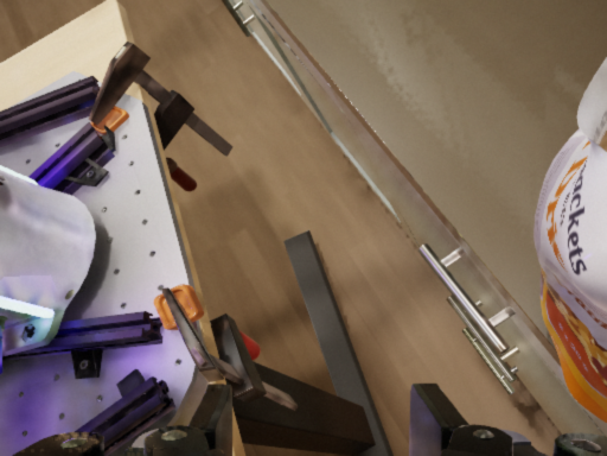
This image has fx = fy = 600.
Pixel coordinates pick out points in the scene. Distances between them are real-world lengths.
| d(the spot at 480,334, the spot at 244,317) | 86.1 centimeters. |
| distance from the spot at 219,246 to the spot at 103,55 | 95.4 centimeters. |
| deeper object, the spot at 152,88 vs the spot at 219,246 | The spot at 219,246. |
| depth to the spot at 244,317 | 154.9 centimeters. |
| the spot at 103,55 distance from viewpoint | 73.6 centimeters. |
